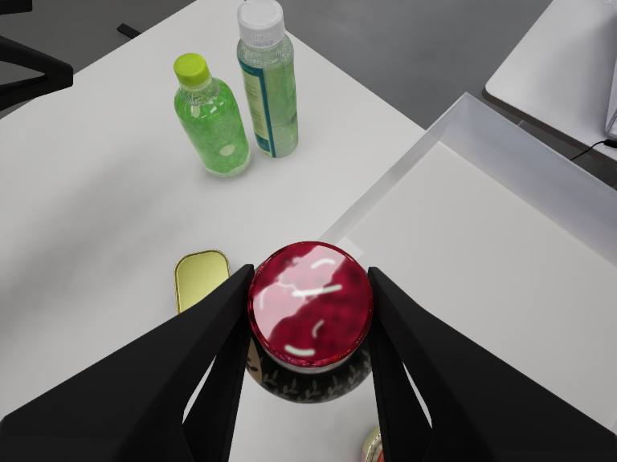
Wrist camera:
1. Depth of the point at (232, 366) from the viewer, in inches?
4 inches
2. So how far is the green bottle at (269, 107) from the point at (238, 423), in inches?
13 inches
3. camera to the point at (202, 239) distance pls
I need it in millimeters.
397 millimeters
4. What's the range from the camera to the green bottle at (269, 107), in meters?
0.35 meters
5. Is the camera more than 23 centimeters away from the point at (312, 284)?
no
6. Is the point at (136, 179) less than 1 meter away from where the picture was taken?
yes
